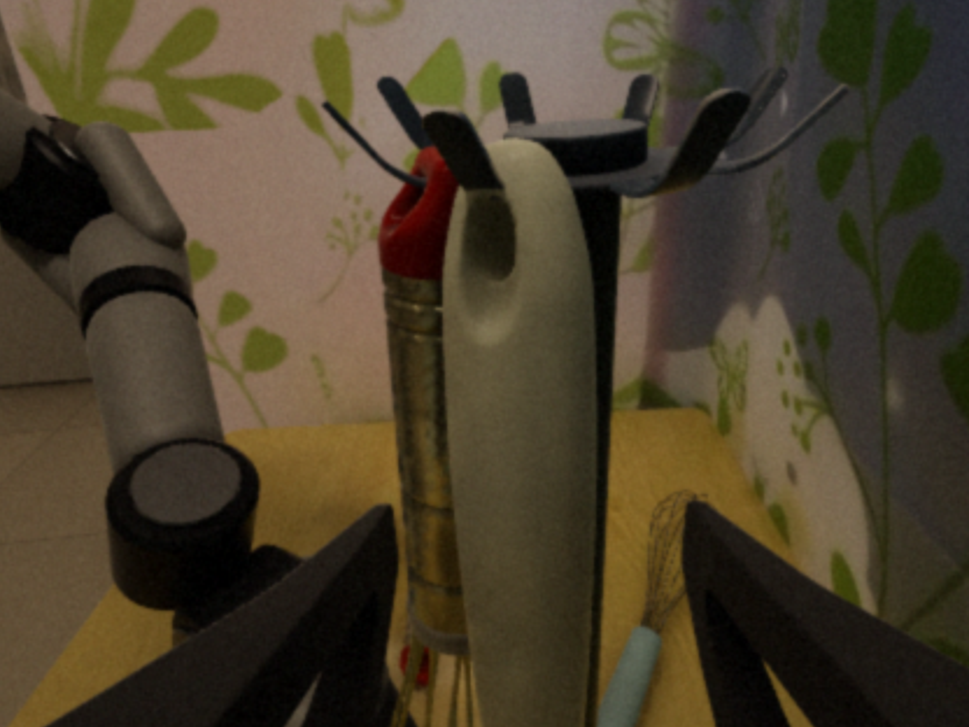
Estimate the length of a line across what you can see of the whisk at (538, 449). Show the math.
Actual size ≈ 2.4 cm
Opposite edges: (450, 449), (596, 449)
Size in the image = 596 − 450 = 146 px
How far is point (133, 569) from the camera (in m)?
0.28
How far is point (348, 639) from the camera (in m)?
0.10
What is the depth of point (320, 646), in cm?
7.5
